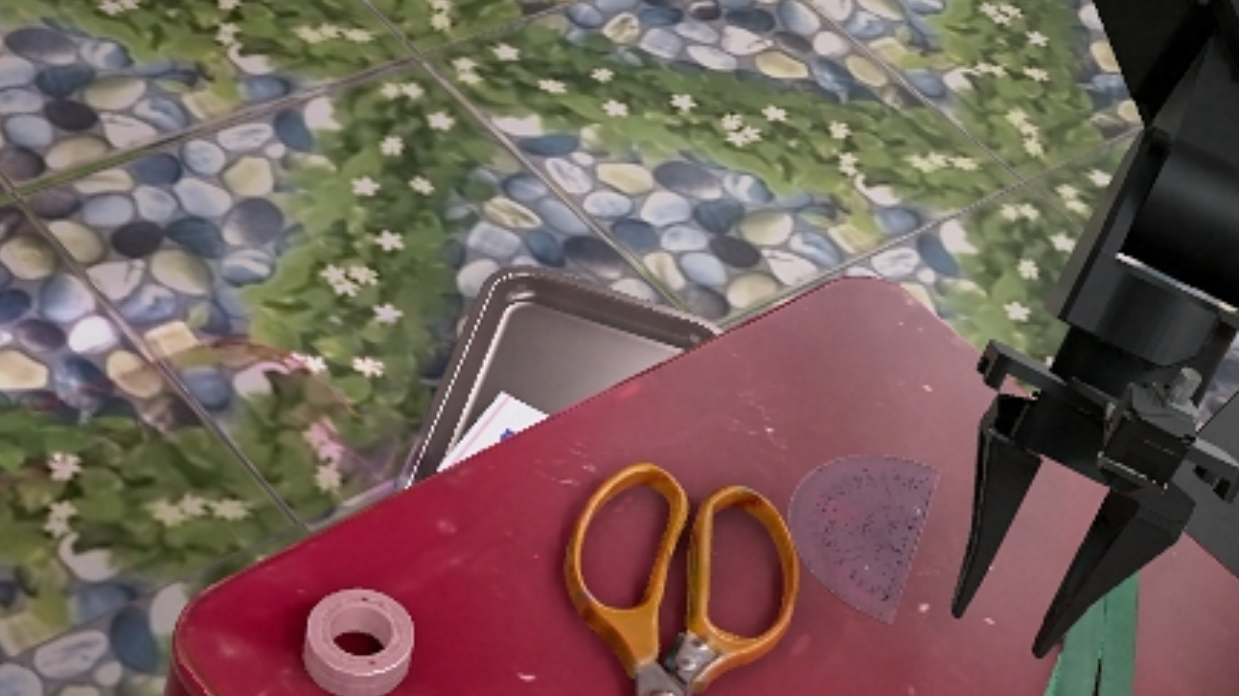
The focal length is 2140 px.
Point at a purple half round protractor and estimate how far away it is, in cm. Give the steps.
Location: (846, 545)
Opposite edges: (790, 506), (916, 547)
Span in the image = √((916 − 790)² + (547 − 506)²) = 133 px
Real span ≈ 5.8 cm
Depth = focal length × real span / span in the image = 2140 × 5.8 / 133 = 93.3 cm
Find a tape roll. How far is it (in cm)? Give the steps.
Location: (357, 668)
Opposite edges: (305, 644), (413, 644)
Span in the image = 413 − 305 = 108 px
Real span ≈ 4.2 cm
Depth = focal length × real span / span in the image = 2140 × 4.2 / 108 = 83.2 cm
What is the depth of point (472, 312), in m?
1.673
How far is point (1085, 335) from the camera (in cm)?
80.3
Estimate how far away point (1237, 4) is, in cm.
80.9
